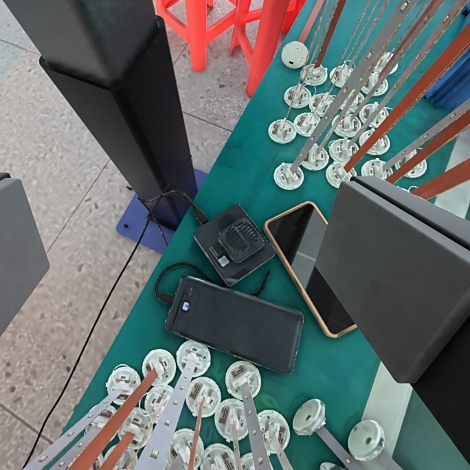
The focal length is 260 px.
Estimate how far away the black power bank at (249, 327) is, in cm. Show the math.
Real size: about 15.6 cm
Edges: (172, 301), (298, 344)
Apparent size = sqrt((298 - 172)^2 + (344 - 301)^2) = 133 px
Depth = focal length * real size / apparent size = 260 * 15.6 / 133 = 30.5 cm
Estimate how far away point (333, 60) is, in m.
0.43
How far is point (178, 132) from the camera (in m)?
0.65
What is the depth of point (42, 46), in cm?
38.6
